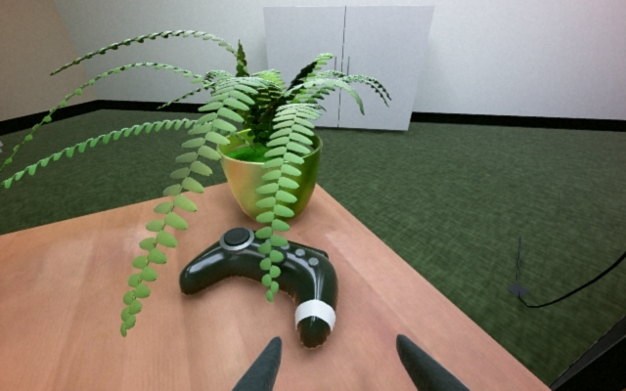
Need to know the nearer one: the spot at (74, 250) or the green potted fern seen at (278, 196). green potted fern seen at (278, 196)
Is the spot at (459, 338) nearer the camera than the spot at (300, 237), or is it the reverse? spot at (459, 338)
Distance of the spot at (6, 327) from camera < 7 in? No
